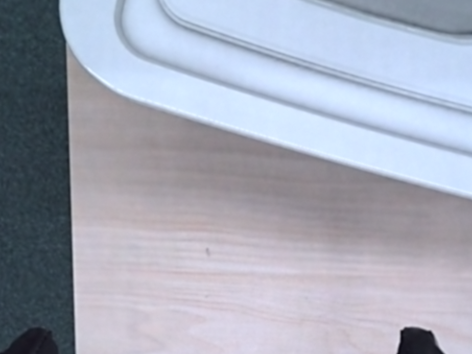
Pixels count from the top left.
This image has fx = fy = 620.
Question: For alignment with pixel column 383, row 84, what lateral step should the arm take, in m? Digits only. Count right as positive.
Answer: 0.054

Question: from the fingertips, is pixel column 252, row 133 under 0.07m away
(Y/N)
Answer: N.

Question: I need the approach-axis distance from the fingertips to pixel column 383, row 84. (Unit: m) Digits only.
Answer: 0.163

